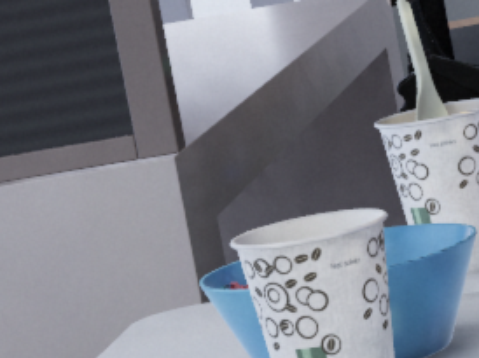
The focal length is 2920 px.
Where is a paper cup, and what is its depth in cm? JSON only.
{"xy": [331, 337], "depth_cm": 160.7}
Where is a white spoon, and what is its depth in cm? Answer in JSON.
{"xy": [423, 107], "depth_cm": 207.1}
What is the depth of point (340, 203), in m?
4.027
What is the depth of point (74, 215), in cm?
248.9
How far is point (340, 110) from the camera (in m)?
4.001
